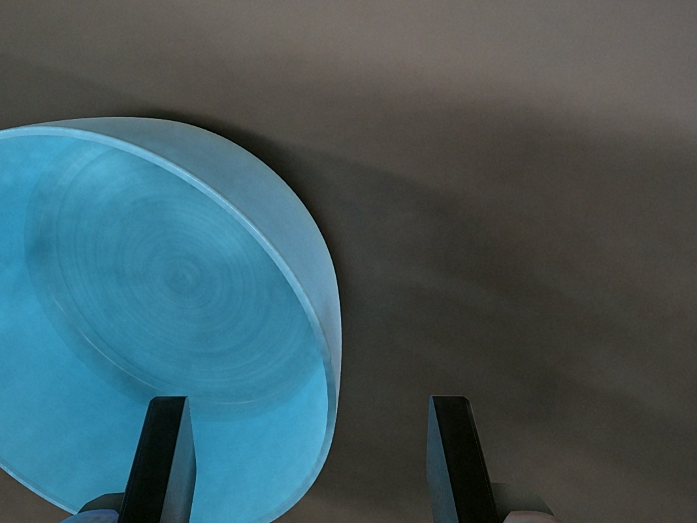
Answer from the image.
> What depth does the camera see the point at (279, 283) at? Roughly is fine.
Somewhere near 22 centimetres.
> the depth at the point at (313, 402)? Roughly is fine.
I'd say 21 centimetres.
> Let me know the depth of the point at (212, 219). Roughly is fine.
It's 21 centimetres away.
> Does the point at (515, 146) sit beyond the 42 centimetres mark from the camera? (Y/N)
N
